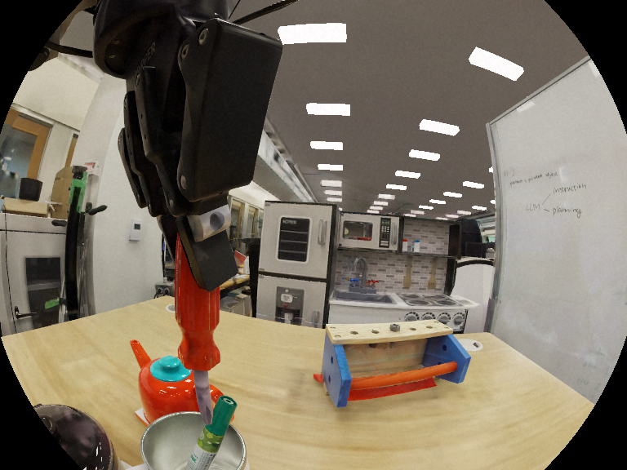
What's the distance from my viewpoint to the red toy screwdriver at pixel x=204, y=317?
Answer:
roughly 3.9 in
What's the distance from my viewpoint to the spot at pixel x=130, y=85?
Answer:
roughly 3.0 in
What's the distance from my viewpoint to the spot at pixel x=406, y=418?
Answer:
roughly 10.3 in
